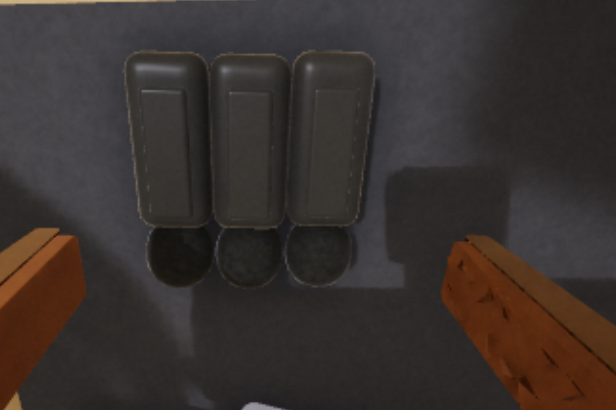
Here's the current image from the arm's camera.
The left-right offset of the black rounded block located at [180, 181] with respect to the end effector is 1.9 cm to the left.
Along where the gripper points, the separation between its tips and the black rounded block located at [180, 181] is 2.3 cm.
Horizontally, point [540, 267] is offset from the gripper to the right.
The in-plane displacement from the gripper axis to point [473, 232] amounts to 6.0 cm to the right and 1.2 cm down.
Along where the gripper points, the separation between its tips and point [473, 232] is 3.7 cm.
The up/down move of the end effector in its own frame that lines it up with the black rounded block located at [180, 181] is 0.9 cm up.
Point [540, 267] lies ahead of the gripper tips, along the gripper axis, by 3.7 cm.
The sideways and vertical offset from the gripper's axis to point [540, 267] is 8.3 cm to the right and 2.4 cm down.
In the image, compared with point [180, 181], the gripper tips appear lower.
